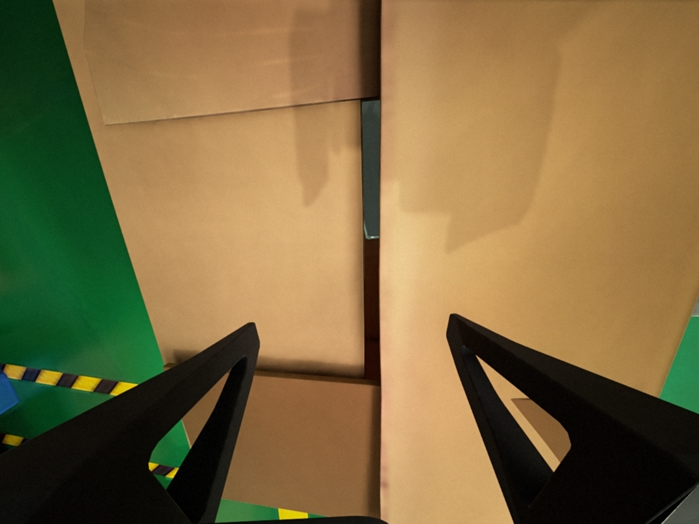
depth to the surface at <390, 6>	4.4 inches
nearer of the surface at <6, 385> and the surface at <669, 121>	the surface at <669, 121>
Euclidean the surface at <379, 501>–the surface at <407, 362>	6.8 inches
